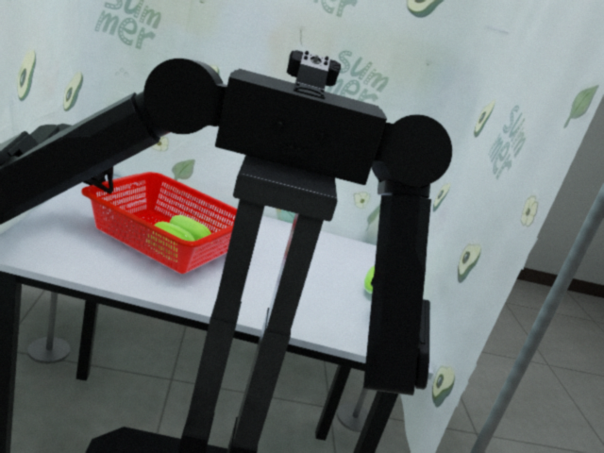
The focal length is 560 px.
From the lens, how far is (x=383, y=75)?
1.54m

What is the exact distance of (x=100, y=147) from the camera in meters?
0.93

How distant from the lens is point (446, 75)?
157.5 centimetres

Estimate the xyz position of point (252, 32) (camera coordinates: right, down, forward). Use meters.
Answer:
(-0.131, -0.511, 1.485)

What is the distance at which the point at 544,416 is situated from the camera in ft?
7.98

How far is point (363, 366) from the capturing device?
1.23 meters

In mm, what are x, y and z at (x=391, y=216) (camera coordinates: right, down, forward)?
(149, -17, 943)

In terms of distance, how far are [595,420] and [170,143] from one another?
2192 mm

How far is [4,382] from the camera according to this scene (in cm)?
130.0

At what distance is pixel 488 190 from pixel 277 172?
517 millimetres

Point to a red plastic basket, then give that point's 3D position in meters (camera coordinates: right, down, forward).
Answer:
(129, 236), at (-0.403, 0.023, 1.319)

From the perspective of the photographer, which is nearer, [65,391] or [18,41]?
[18,41]

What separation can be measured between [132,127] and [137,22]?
69.7 cm

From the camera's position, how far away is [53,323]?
6.458ft

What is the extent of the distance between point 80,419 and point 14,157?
43.61 inches

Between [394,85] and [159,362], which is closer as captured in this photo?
[394,85]

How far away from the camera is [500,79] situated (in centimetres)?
135.8

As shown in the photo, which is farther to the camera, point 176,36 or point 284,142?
point 176,36
